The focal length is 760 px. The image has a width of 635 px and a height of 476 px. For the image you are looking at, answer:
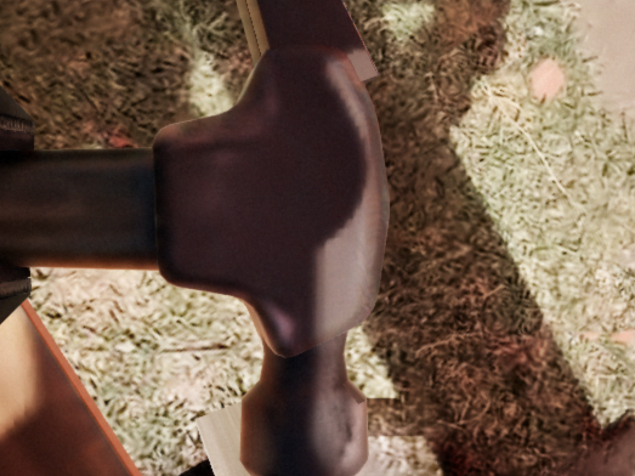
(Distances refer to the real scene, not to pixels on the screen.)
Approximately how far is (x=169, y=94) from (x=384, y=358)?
0.437 metres

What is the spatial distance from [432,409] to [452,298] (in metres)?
0.153

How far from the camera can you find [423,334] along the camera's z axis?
1024 millimetres

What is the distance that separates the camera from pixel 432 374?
102.6 cm

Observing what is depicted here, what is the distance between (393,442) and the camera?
1011 millimetres

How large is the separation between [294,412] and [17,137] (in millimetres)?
78

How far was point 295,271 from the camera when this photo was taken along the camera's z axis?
0.517ft

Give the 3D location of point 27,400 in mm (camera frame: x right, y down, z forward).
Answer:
(-98, 55, 260)

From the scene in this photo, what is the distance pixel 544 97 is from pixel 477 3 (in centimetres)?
16.2

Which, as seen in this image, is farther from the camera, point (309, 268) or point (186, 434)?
point (186, 434)

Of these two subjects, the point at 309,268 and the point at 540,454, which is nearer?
the point at 309,268

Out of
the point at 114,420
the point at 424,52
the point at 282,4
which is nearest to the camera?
the point at 282,4

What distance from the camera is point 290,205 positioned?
15.7 cm

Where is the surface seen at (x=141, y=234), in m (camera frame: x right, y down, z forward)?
(-0.036, -0.001, 0.155)

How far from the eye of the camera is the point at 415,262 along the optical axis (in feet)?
3.354

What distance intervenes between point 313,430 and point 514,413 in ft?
3.160

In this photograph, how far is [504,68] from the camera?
105.8 centimetres

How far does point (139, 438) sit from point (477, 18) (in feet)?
2.334

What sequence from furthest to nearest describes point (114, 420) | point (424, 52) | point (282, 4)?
1. point (424, 52)
2. point (114, 420)
3. point (282, 4)

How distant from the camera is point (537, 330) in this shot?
3.503 feet

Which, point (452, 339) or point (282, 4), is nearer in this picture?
point (282, 4)

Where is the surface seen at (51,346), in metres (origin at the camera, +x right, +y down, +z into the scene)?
(-0.092, 0.037, 0.266)

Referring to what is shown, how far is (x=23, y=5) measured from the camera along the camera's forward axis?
898mm
